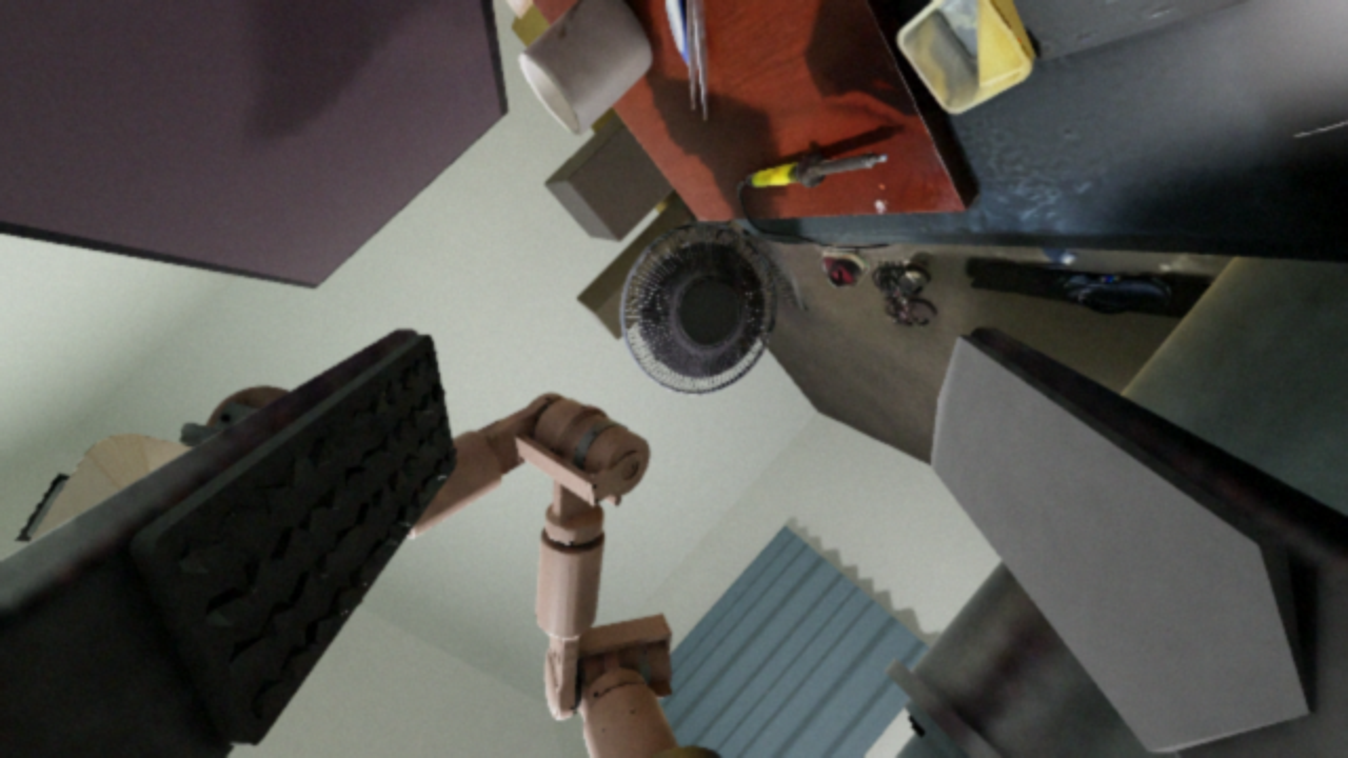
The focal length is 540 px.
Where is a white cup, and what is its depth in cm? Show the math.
Position in the image: (601, 41)
Opposite edges: (541, 103), (634, 14)
Size in the image = sqrt((634 - 541)^2 + (103 - 14)^2) = 129 px
Physical size ≈ 12.0 cm
Distance = focal length * physical size / size in the image = 540 * 12.0 / 129 = 50.2 cm
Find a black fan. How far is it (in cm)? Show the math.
Position in the image: (702, 306)
Opposite edges: (690, 223), (707, 393)
Size in the image = sqrt((707 - 690)^2 + (393 - 223)^2) = 171 px
Physical size ≈ 37.4 cm
Distance = focal length * physical size / size in the image = 540 * 37.4 / 171 = 118.1 cm
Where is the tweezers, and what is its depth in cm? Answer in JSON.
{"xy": [700, 53], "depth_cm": 43.2}
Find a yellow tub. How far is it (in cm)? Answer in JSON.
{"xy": [982, 43], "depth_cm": 26.7}
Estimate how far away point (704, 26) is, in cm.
41.3
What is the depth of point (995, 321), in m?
1.69
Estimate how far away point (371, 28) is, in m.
0.36
